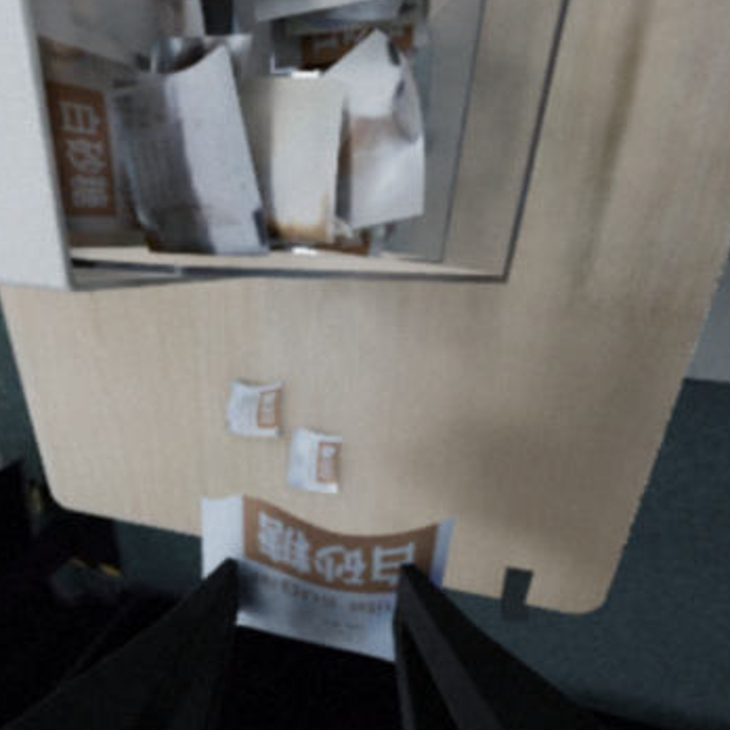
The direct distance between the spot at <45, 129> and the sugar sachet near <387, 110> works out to 9.2 centimeters.
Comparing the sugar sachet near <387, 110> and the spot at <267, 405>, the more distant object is the spot at <267, 405>.
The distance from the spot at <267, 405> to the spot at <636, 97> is 31.9 centimeters.
